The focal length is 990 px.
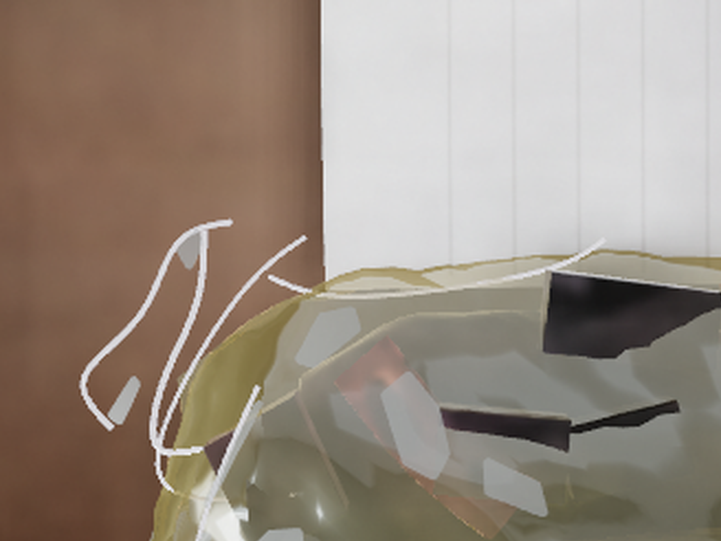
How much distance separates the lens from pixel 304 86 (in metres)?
0.13

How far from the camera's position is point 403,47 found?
0.12 metres

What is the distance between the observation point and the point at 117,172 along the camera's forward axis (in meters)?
0.13

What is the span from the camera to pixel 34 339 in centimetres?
13.5

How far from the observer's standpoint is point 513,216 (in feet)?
0.38

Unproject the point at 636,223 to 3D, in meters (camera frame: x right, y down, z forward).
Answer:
(0.032, -0.005, 0.114)

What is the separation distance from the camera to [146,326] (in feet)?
0.44

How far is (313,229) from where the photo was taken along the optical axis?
13.3 centimetres

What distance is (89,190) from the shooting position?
13.4 cm

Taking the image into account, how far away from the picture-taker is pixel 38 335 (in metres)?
0.14

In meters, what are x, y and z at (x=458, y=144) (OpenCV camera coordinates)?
(0.011, -0.014, 0.116)
